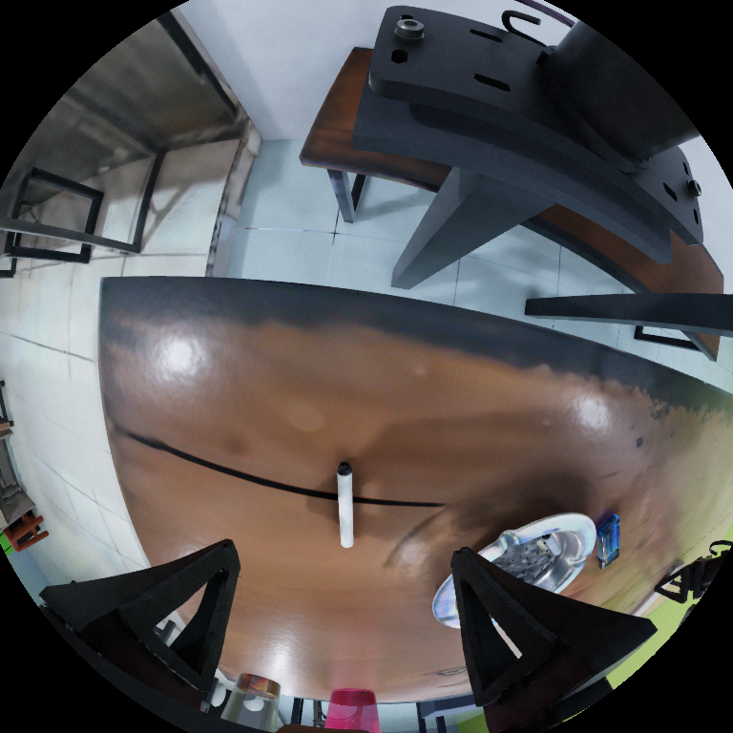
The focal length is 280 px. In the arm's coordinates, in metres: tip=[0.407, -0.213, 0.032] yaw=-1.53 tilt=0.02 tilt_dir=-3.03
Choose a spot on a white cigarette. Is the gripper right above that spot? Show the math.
White cigarette: at (346, 531)
Where the gripper would land: (347, 517)
Gap right in the image ~ -0.001 m
Gap up in the image ~ -0.009 m
Image right, in the arm's axes = (cos(yaw), sin(yaw)) = (cos(-1.53), sin(-1.53)) = (0.041, -0.999)
Image up, in the arm's axes = (-sin(yaw), cos(yaw)) = (0.999, 0.041)
Move = gap right * image right + gap up * image up = -0.001 * (0.041, -0.999) + (-0.009) * (0.999, 0.041) = (-0.009, 0.001) m
New position = tip + move = (0.407, -0.213) + (-0.009, 0.001) = (0.398, -0.212) m
Length of the move = sqrt((-0.009)**2 + 0.001**2) = 0.009 m
Lined up (within 0.02 m)? 0.009 < 0.02, so yes
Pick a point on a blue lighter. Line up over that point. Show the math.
Blue lighter: at (607, 556)
Where the gripper would land: (347, 517)
Gap right in the image ~ 0.210 m
Gap up in the image ~ -0.089 m
Image right, in the arm's axes = (cos(yaw), sin(yaw)) = (cos(-1.53), sin(-1.53)) = (0.041, -0.999)
Image up, in the arm's axes = (-sin(yaw), cos(yaw)) = (0.999, 0.041)
Move = gap right * image right + gap up * image up = 0.210 * (0.041, -0.999) + (-0.089) * (0.999, 0.041) = (-0.080, -0.213) m
New position = tip + move = (0.407, -0.213) + (-0.080, -0.213) = (0.327, -0.426) m
Length of the move = sqrt((-0.080)**2 + (-0.213)**2) = 0.228 m
Lined up before moving (within 0.02 m)? 0.228 >= 0.02, so no
